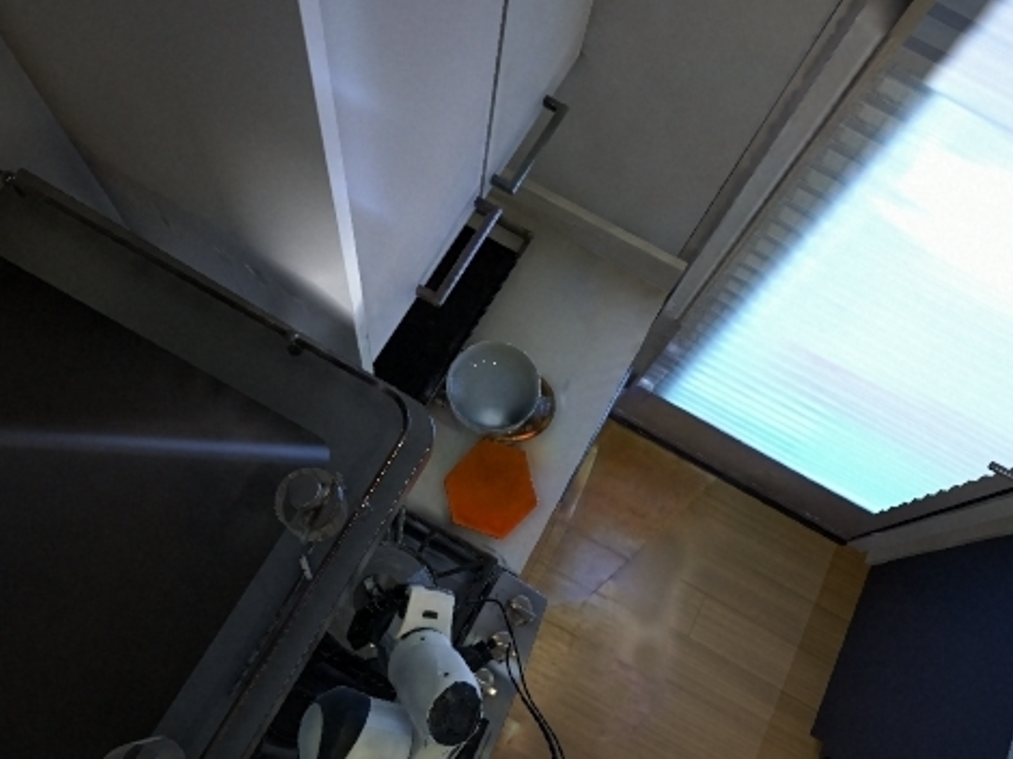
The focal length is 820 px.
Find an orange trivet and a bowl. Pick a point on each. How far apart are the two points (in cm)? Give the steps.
Orange trivet: at (492, 479), depth ≈ 156.6 cm
Bowl: at (481, 395), depth ≈ 158.6 cm
Offset in the image plane ≈ 16.1 cm
Depth offset = 158.6 - 156.6 = 2.0 cm
Straight-line distance = √(offset in the image plane² + depth offset²) = √(16.1² + 2.0²) = 16.2 cm
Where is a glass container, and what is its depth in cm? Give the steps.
Pixel: (324, 507)
Opposite edges: (286, 526), (342, 477)
Span in the image = √((342 - 286)² + (526 - 477)²) = 74 px
Physical span ≈ 5.9 cm
Depth = focal length · physical span / span in the image = 820 · 5.9 / 74 = 65.4 cm
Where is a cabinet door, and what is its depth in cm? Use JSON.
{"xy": [550, 18], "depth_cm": 102.3}
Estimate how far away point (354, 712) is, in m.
0.94
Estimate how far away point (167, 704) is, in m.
0.66
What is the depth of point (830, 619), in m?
2.48
